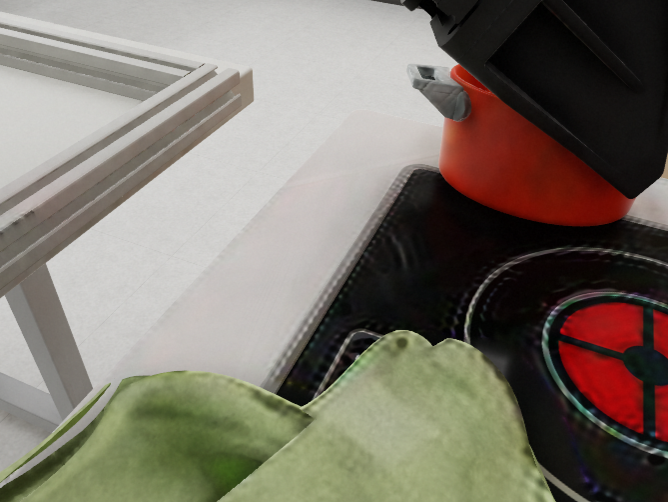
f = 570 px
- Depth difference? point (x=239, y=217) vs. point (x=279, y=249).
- 875 mm
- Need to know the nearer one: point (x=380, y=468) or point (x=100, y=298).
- point (x=380, y=468)
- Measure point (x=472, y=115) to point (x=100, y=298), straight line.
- 832 mm
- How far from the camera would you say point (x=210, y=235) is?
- 1041 mm
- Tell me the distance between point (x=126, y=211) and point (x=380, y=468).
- 1052 mm
